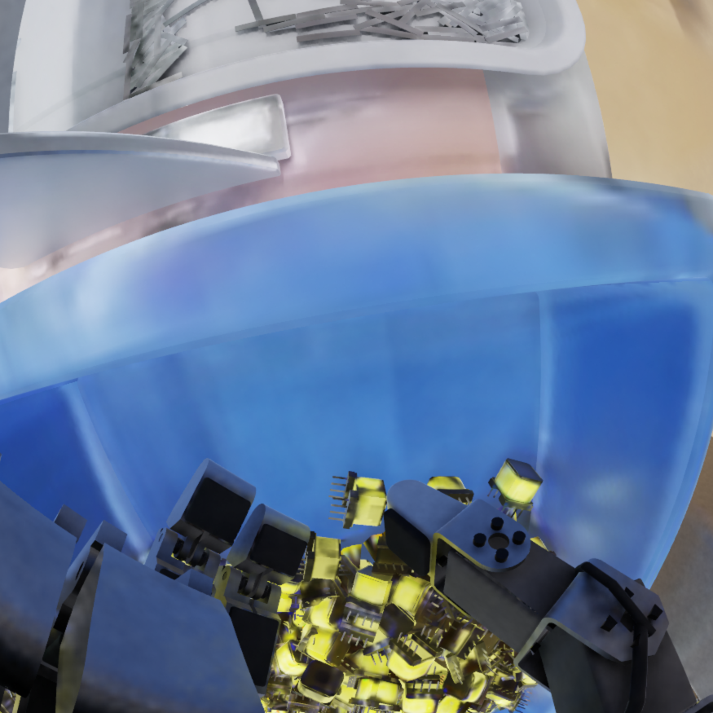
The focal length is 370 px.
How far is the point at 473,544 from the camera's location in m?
0.090

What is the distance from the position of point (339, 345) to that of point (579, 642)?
12.4cm

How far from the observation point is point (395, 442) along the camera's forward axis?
0.493 ft

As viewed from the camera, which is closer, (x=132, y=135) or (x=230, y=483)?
(x=132, y=135)

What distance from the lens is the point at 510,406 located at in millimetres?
149

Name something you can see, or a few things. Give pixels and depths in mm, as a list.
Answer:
- electrical component (363,499): 138 mm

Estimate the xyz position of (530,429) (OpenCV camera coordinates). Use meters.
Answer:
(0.081, 0.033, 0.154)

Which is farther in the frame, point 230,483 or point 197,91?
point 230,483

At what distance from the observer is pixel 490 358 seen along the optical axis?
143 mm

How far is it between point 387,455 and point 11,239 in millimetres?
167

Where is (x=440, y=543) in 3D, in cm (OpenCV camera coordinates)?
(2.6, 5.7, 10.0)

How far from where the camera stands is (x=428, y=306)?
0.136 m

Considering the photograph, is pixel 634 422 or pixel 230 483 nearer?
pixel 634 422

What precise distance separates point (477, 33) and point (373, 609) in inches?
9.80

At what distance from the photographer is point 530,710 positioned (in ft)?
0.501

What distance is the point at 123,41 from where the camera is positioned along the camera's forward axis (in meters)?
0.093

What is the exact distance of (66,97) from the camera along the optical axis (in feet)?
0.317

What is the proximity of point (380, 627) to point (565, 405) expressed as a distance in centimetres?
12.8
